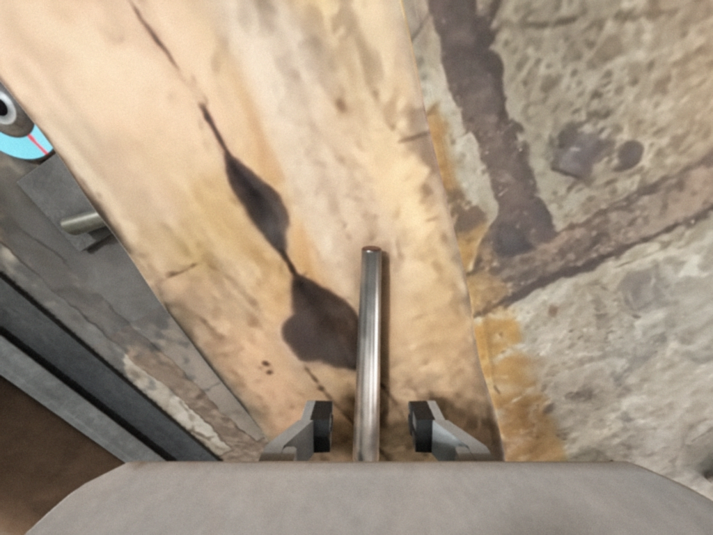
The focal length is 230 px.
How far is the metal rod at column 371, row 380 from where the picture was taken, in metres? Somewhere near 0.140 m.
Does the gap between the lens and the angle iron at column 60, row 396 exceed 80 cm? no
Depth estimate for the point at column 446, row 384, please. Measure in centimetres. Around 15.8 cm.
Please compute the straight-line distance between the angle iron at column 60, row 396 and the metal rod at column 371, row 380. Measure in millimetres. I get 462 mm.
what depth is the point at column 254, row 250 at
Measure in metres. Roughly 0.129 m from the viewpoint.
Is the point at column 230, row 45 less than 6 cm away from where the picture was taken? no
